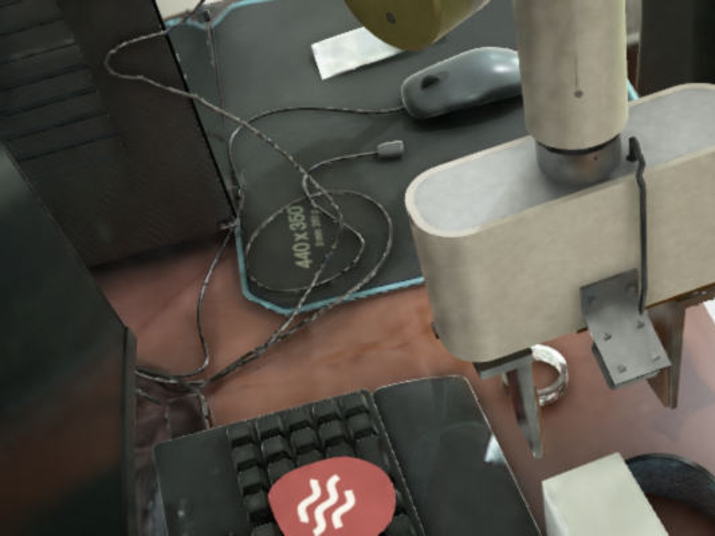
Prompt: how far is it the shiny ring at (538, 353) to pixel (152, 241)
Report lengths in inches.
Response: 12.9 inches

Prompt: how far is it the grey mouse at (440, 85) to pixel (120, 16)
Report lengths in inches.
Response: 12.2 inches

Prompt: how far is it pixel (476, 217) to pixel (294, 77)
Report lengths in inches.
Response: 24.5 inches

